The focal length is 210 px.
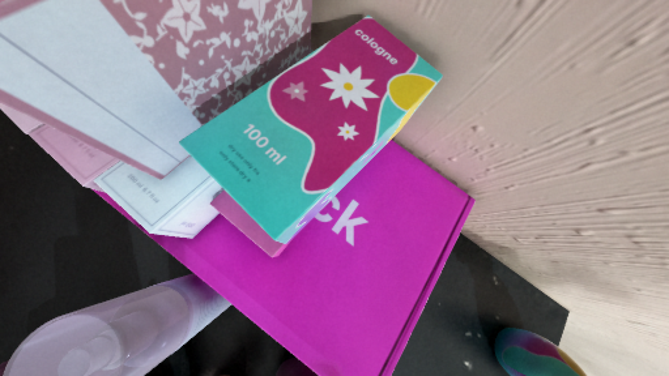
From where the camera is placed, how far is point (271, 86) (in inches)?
4.31

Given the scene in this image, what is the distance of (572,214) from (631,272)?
84 mm

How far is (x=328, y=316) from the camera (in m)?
0.172

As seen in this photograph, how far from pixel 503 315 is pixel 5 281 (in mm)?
634

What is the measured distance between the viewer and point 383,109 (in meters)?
0.116

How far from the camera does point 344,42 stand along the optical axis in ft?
0.413

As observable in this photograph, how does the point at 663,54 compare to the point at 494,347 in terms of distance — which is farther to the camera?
the point at 494,347

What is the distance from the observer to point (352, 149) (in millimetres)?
105

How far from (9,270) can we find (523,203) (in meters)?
0.572

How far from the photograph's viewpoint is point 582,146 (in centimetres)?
13.0

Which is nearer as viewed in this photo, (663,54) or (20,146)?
(663,54)

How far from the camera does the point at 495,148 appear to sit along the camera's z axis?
168 mm

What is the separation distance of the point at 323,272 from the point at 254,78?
16.2 cm

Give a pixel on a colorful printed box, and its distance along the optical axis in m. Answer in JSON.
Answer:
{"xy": [340, 84], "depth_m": 0.116}

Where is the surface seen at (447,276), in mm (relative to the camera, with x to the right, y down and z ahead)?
(164, 128, 301)

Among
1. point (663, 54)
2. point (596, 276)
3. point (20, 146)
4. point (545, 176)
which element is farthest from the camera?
point (20, 146)

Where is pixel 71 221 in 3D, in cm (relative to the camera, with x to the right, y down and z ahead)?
(-33.6, 4.3, 26.5)

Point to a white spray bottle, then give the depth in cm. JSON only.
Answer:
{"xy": [205, 303], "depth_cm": 17.6}

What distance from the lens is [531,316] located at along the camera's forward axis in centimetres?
30.1
